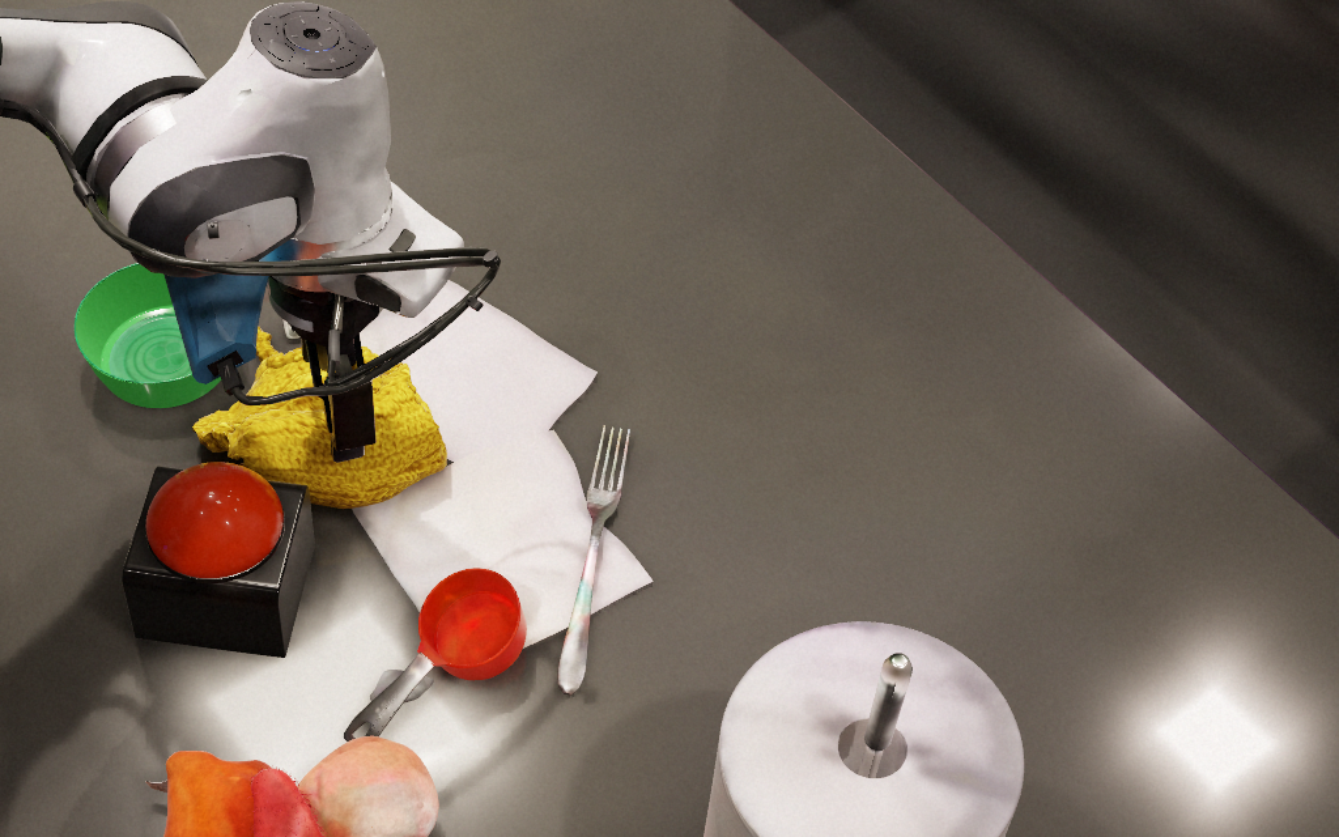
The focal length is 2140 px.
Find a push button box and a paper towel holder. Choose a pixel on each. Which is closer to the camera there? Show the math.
Push button box: pixel (195, 551), depth: about 138.4 cm
Paper towel holder: pixel (895, 674), depth: about 111.4 cm
Comparison: 111.4 < 138.4
Closer to the camera: paper towel holder
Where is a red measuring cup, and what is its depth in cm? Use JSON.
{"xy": [483, 617], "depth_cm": 146.8}
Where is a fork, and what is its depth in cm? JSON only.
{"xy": [574, 659], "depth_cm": 146.5}
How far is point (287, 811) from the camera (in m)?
1.300
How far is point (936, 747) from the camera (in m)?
1.192
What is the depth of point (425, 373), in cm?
161.3
